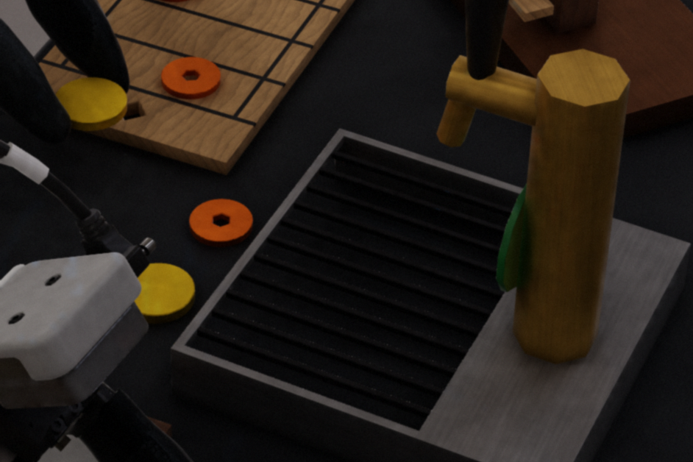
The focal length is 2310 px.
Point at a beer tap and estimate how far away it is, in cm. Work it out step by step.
Pixel: (538, 346)
Edges: (348, 459), (620, 65)
Apparent size = sqrt((620 - 348)^2 + (459 - 65)^2) = 479 px
True size ≈ 18.1 cm
Distance = focal length * true size / apparent size = 2310 * 18.1 / 479 = 87.3 cm
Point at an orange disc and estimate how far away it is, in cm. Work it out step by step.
Pixel: (204, 215)
Edges: (189, 222), (252, 222)
Apparent size = 252 - 189 = 63 px
True size ≈ 2.6 cm
Distance = focal length * true size / apparent size = 2310 * 2.6 / 63 = 95.3 cm
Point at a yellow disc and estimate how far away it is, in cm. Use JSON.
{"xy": [84, 107], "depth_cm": 94.7}
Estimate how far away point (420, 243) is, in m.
0.913
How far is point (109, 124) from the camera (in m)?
0.945
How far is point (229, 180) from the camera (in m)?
0.974
